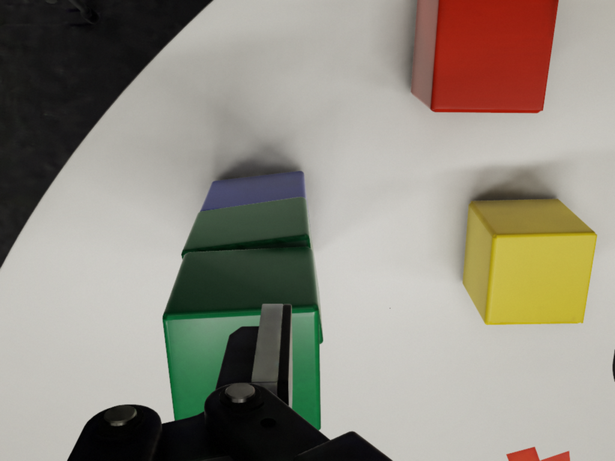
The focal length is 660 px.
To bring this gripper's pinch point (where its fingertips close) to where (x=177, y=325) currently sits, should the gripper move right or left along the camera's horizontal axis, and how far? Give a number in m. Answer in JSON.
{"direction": "left", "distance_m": 0.076}

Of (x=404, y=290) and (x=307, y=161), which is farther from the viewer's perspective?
(x=404, y=290)

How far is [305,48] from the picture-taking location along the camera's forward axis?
326 millimetres

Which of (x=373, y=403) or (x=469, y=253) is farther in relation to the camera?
(x=373, y=403)

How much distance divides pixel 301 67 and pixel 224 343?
0.168 meters

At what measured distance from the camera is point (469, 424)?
410 mm

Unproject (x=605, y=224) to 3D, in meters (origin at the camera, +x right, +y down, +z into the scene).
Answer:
(0.164, -0.003, 0.364)

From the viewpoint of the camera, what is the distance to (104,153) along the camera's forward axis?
34.2 cm

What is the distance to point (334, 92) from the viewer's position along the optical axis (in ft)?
1.095

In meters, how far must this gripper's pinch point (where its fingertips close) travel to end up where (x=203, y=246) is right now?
0.118

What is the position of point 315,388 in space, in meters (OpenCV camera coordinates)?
(0.002, 0.052, 0.219)

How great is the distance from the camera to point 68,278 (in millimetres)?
366

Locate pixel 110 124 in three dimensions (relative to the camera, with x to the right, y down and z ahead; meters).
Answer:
(-0.100, -0.054, 0.336)

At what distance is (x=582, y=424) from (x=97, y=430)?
38.3cm

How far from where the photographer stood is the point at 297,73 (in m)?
0.330

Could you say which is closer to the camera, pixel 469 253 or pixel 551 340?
pixel 469 253

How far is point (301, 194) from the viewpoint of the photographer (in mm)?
308

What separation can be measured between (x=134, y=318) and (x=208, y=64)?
149mm

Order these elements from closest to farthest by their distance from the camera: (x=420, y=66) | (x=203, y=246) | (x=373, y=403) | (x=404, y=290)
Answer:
1. (x=203, y=246)
2. (x=420, y=66)
3. (x=404, y=290)
4. (x=373, y=403)

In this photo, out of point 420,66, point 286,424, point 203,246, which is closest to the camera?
point 286,424

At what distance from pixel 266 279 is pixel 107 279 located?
171 mm

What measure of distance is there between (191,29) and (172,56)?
0.64 inches

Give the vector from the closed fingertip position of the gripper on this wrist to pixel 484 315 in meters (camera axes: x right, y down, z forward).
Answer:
(0.053, 0.019, 0.161)

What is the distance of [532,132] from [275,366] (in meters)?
0.264

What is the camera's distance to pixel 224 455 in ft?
0.345

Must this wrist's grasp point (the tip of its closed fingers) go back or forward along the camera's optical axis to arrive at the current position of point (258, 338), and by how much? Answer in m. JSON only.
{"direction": "back", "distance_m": 0.033}

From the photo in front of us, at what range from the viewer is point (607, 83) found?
1.103 ft
